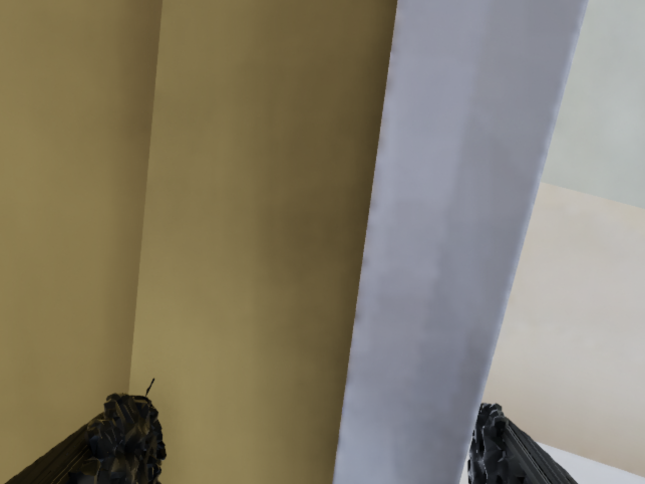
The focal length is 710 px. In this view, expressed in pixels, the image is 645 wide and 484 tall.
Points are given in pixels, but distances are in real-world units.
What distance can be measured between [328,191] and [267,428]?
0.150 ft

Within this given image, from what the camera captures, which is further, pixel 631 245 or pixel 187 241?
pixel 631 245

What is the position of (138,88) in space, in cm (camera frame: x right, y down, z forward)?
(-3.6, -3.0, 13.9)

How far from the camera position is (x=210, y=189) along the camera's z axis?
11.5 centimetres

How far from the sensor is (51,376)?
0.169m

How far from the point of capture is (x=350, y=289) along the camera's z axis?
0.113 m

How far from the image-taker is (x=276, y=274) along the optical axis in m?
0.116

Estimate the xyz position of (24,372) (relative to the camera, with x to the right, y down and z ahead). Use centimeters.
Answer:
(-7.2, 3.1, 17.1)

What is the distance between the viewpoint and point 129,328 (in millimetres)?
158

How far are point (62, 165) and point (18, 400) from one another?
6.4 centimetres

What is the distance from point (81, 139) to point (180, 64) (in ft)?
0.151

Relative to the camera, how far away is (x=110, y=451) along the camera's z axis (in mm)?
81

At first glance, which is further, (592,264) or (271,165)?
(592,264)

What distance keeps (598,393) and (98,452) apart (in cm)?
30.7

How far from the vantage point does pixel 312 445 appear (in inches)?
4.91

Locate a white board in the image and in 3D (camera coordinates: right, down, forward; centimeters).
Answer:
[485, 147], at (1.4, -0.8, 6.0)

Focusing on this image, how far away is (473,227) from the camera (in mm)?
64

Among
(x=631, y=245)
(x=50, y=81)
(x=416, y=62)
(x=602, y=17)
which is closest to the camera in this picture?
(x=416, y=62)
